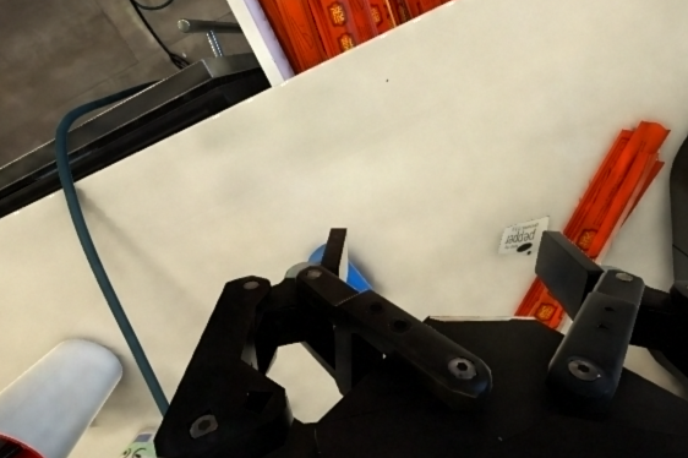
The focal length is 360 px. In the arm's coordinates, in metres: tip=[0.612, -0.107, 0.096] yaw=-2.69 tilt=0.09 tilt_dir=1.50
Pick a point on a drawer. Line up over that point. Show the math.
Drawer: at (250, 21)
Where the gripper would land: (417, 156)
Offset right in the picture ≈ -0.145 m
Offset up in the picture ≈ 0.096 m
Picture right, in the arm's axes = (cos(yaw), sin(yaw)) = (cos(-2.69), sin(-2.69)) = (-0.900, -0.436)
Picture up, in the arm's axes = (-sin(yaw), cos(yaw)) = (0.436, -0.900)
Move = offset right * picture right + offset up * picture up = -0.145 * (-0.900, -0.436) + 0.096 * (0.436, -0.900) = (0.172, -0.023) m
Goal = tip + move = (0.612, -0.107) + (0.172, -0.023) = (0.784, -0.130) m
Distance to move = sqrt(0.172^2 + (-0.023)^2) = 0.174 m
Lined up before the move (within 0.02 m)? 0.174 >= 0.02, so no
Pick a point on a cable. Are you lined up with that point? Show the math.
Cable: at (129, 330)
Where the gripper would land: (417, 156)
Offset right in the picture ≈ -0.244 m
Offset up in the picture ≈ -0.145 m
Picture right, in the arm's axes = (cos(yaw), sin(yaw)) = (cos(-2.69), sin(-2.69)) = (-0.900, -0.436)
Picture up, in the arm's axes = (-sin(yaw), cos(yaw)) = (0.436, -0.900)
Move = offset right * picture right + offset up * picture up = -0.244 * (-0.900, -0.436) + (-0.145) * (0.436, -0.900) = (0.156, 0.237) m
Goal = tip + move = (0.612, -0.107) + (0.156, 0.237) = (0.768, 0.130) m
Distance to move = sqrt(0.156^2 + 0.237^2) = 0.284 m
Lined up (within 0.02 m)? 0.284 >= 0.02, so no
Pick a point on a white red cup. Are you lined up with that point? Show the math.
White red cup: at (61, 405)
Where the gripper would land: (417, 156)
Offset right in the picture ≈ -0.322 m
Offset up in the picture ≈ -0.228 m
Picture right, in the arm's axes = (cos(yaw), sin(yaw)) = (cos(-2.69), sin(-2.69)) = (-0.900, -0.436)
Picture up, in the arm's axes = (-sin(yaw), cos(yaw)) = (0.436, -0.900)
Move = offset right * picture right + offset up * picture up = -0.322 * (-0.900, -0.436) + (-0.228) * (0.436, -0.900) = (0.190, 0.346) m
Goal = tip + move = (0.612, -0.107) + (0.190, 0.346) = (0.802, 0.239) m
Distance to move = sqrt(0.190^2 + 0.346^2) = 0.395 m
Lined up (within 0.02 m)? 0.395 >= 0.02, so no
